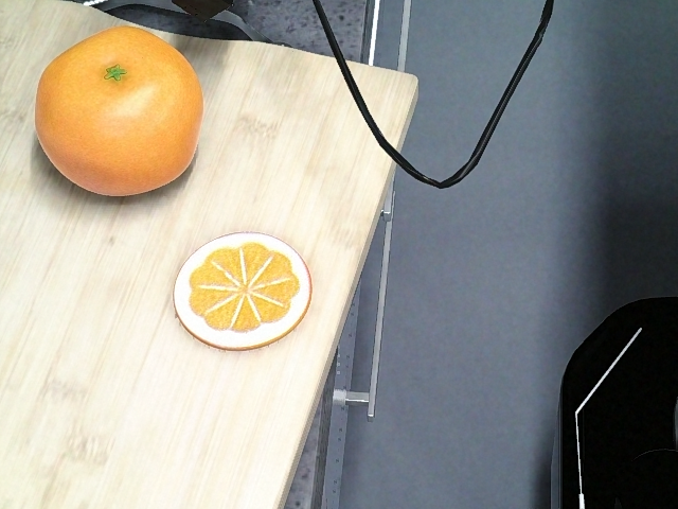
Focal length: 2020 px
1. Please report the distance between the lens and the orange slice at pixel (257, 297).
Around 84.0 cm.
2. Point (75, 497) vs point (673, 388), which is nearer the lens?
Point (75, 497).
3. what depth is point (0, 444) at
Around 80.8 cm.
